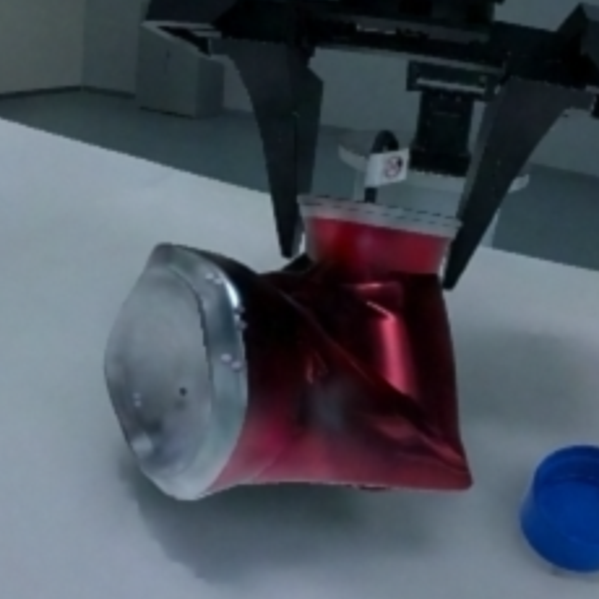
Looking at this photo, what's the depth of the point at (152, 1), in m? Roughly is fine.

Depth: 0.13m.

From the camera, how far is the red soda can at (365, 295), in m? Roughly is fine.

Somewhere near 0.13m.

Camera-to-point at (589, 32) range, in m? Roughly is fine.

0.10m from the camera.

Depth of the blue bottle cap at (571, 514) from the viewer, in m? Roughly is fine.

Depth: 0.12m.

